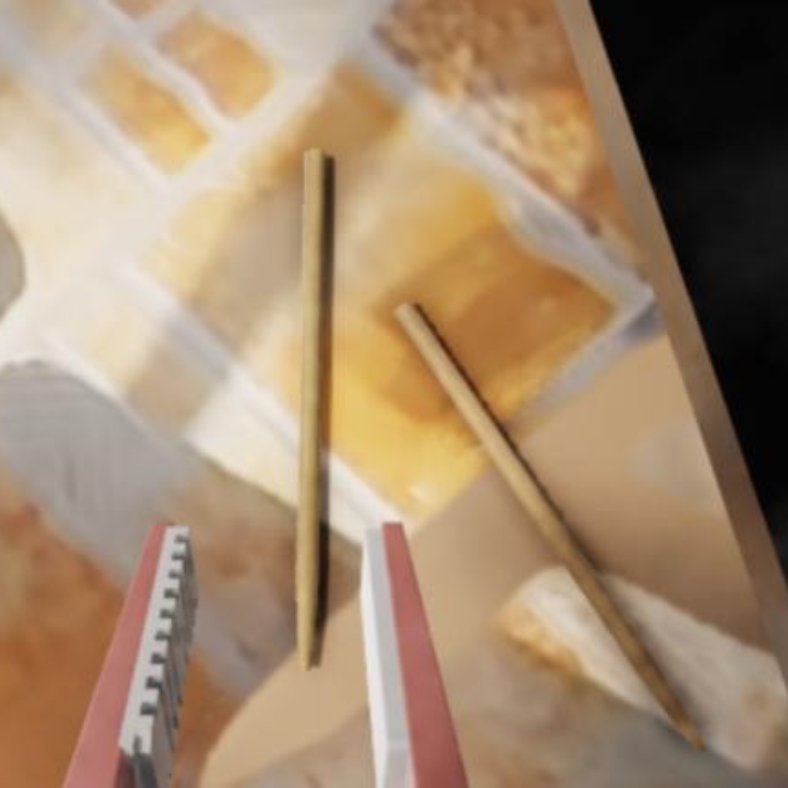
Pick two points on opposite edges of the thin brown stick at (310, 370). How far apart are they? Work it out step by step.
Actual size ≈ 16.8 cm
Edge pixels: (305, 670), (314, 149)
Apparent size = √((314 − 305)² + (670 − 149)²) = 521 px
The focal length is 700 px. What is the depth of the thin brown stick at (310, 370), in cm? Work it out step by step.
Distance from the camera = focal length × actual size / apparent size = 700 × 16.8 / 521 = 22.6 cm
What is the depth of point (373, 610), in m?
0.112
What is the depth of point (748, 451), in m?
0.093
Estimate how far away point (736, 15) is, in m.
0.097
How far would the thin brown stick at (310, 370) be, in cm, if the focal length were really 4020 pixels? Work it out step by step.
Distance from the camera = focal length × actual size / apparent size = 4020 × 16.8 / 521 = 129.6 cm
